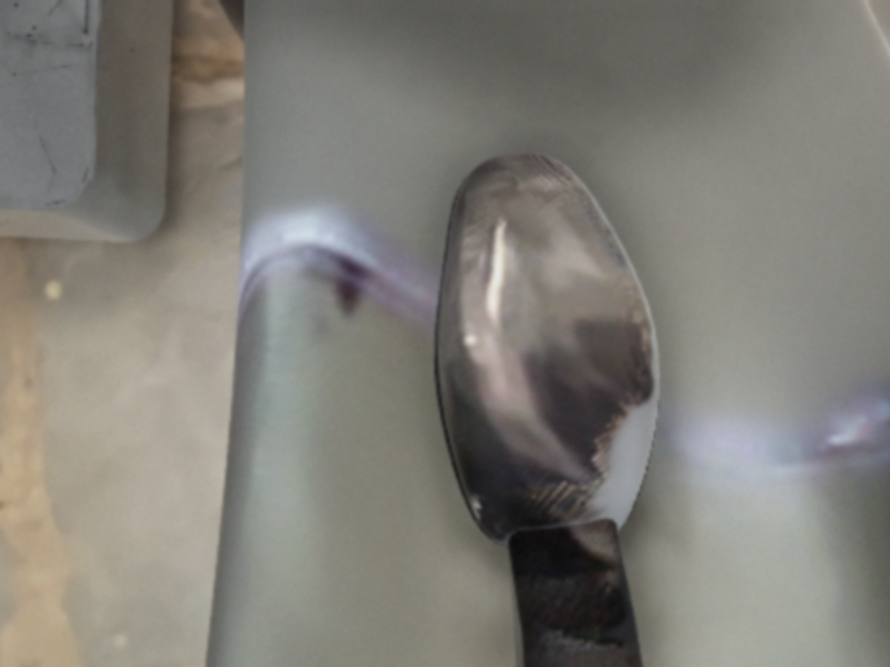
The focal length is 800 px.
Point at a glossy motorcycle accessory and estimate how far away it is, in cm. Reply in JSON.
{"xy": [533, 364], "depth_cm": 18.6}
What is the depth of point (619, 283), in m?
0.19
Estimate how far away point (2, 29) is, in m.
0.87
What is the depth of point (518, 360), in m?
0.19
